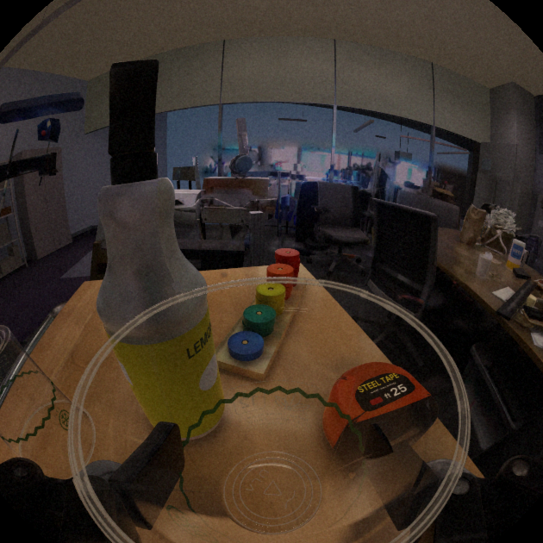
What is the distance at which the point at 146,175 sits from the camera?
3.73 inches

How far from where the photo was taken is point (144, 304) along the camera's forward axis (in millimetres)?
100

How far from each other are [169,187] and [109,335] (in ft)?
0.276

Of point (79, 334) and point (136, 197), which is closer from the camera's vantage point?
point (136, 197)

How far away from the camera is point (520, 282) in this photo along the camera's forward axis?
0.847 m

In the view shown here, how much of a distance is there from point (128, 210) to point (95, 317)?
11.55 inches

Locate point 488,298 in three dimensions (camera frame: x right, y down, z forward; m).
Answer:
(0.887, 0.109, 0.699)

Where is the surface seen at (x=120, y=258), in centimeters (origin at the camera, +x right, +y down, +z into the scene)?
(-7.1, -0.6, 9.8)

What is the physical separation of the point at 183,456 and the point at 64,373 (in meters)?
0.236

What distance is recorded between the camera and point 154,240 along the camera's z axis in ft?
0.336

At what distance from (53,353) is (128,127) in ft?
0.979

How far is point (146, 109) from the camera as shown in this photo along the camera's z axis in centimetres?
8.1

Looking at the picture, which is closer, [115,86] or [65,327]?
[115,86]

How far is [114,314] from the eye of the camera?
0.318ft

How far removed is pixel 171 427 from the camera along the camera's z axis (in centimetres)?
6.5

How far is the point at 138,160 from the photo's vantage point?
0.089 m

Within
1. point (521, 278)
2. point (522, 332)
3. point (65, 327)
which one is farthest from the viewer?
point (521, 278)

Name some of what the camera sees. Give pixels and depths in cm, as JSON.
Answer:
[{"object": "red disc", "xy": [283, 257], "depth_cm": 34.7}, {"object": "clear cup", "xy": [252, 393], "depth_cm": 9.9}]
